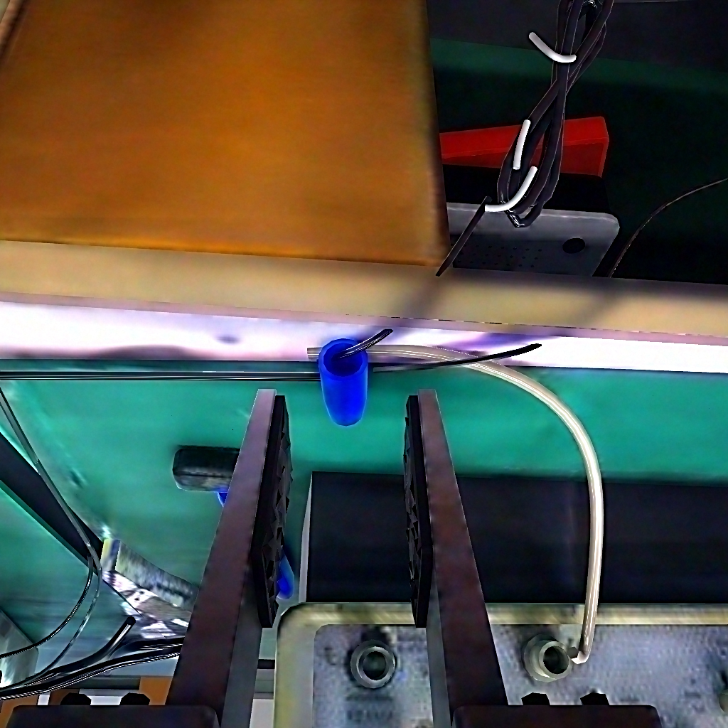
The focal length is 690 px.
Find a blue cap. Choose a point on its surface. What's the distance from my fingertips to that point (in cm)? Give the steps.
Where the fingertips would meet: pixel (347, 433), depth ≈ 16.1 cm
Blue cap: pixel (347, 387), depth ≈ 15.3 cm
Ahead = object depth − fingertip depth = 15.3 − 16.1 = -0.8 cm
Right of the fingertips ≈ 0.0 cm
Down from the fingertips ≈ -1.1 cm
Distance = √(ahead² + right² + down²) = √((-0.8)² + 0.0² + (-1.1)²) = 1.4 cm
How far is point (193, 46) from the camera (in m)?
0.20
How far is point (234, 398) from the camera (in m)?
0.18
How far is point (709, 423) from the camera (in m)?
0.19
